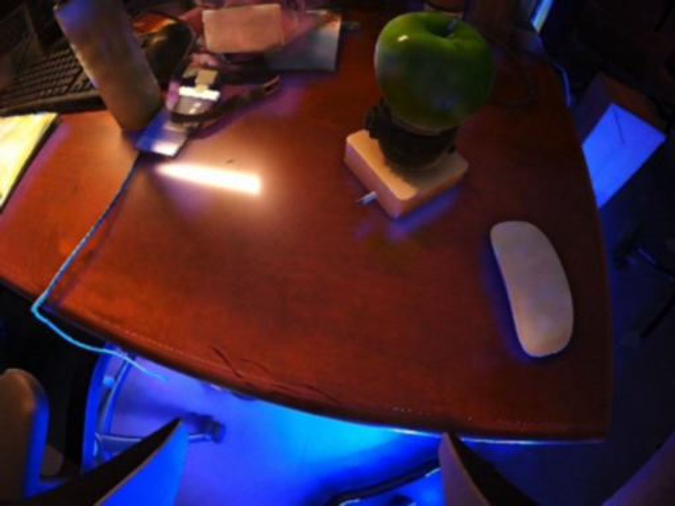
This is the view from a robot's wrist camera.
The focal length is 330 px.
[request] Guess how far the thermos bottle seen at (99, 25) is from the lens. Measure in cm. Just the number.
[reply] 20
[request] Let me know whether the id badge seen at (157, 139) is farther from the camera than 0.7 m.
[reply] no
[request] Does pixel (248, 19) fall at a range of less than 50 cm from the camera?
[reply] yes
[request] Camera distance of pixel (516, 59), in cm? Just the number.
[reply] 37
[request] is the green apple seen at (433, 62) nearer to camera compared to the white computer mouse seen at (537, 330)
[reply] yes
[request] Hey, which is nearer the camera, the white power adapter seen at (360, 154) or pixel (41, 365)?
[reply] white power adapter seen at (360, 154)
